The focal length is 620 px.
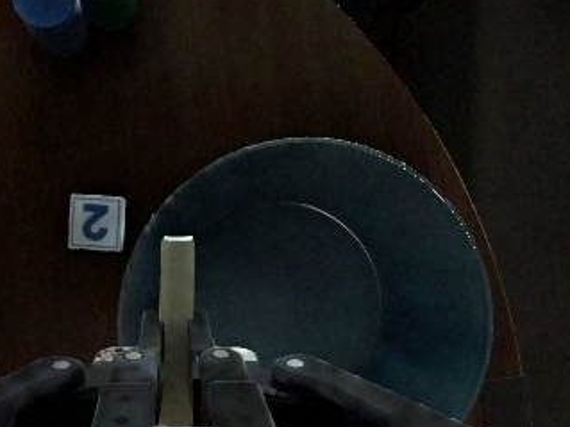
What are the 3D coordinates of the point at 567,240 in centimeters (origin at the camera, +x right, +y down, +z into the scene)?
(45.3, 4.9, 114.9)

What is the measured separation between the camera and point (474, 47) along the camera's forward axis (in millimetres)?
1139

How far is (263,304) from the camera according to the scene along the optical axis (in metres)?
0.349

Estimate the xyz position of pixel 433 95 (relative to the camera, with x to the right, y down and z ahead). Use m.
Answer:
(0.267, -0.220, 1.280)

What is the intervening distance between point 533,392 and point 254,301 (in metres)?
0.935

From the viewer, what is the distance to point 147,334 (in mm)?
177

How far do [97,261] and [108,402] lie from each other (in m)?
0.220

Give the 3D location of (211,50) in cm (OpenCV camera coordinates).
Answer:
(-4.2, -8.9, 34.7)

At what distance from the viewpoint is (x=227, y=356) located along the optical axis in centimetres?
16.0

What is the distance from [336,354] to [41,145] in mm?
201

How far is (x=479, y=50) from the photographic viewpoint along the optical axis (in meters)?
1.131

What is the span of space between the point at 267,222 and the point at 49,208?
12.1cm

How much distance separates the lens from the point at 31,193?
32.5cm

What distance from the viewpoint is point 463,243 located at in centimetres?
31.3

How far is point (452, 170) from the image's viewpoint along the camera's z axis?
37.7 cm

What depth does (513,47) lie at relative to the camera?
3.681 feet

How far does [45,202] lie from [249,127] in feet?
0.394
